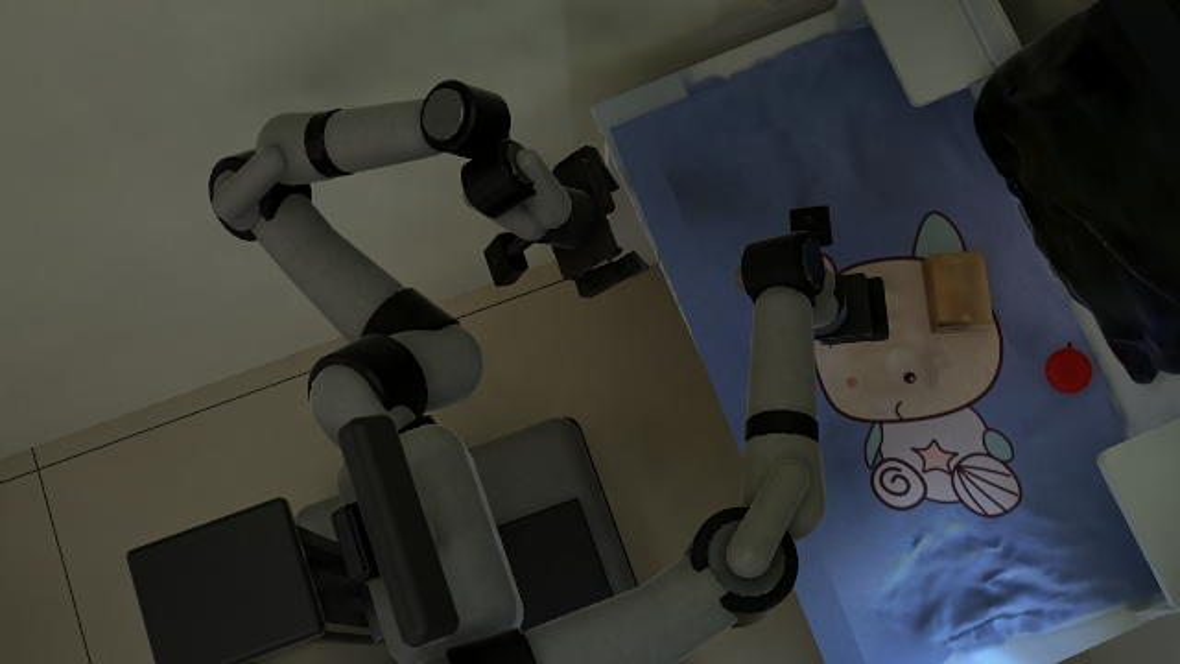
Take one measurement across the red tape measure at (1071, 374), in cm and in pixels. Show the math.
True span ≈ 5.3 cm
Endpoints: (1051, 354), (1085, 388)
Apparent span = √((1085 − 1051)² + (388 − 354)²) = 48 px
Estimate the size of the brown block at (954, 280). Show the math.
True span ≈ 9.1 cm
Endpoints: (951, 253), (962, 331)
Apparent span = √((962 − 951)² + (331 − 253)²) = 79 px
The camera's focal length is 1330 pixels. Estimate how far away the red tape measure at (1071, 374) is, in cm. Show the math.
Distance from the camera = focal length × true span / apparent span = 1330 × 5.3 / 48 = 146.9 cm
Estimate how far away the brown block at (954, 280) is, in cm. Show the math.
Distance from the camera = focal length × true span / apparent span = 1330 × 9.1 / 79 = 153.2 cm
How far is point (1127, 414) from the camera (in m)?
1.508
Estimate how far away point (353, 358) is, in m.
1.186
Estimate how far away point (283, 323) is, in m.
2.133
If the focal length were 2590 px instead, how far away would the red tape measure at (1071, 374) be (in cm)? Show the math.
Distance from the camera = focal length × true span / apparent span = 2590 × 5.3 / 48 = 286.0 cm
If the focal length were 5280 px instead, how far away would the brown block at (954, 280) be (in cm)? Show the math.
Distance from the camera = focal length × true span / apparent span = 5280 × 9.1 / 79 = 608.2 cm
